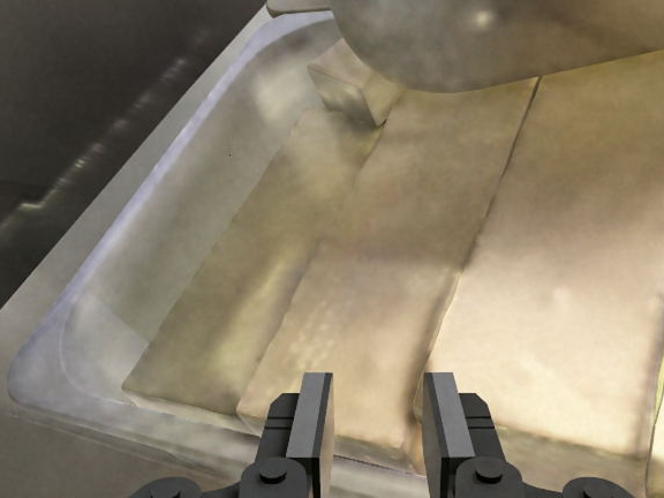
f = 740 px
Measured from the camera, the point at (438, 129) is 35.4 centimetres away.
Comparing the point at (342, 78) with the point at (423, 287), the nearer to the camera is the point at (423, 287).
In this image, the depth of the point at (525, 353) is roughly 25.3 centimetres.
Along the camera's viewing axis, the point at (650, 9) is 29.1 centimetres out.
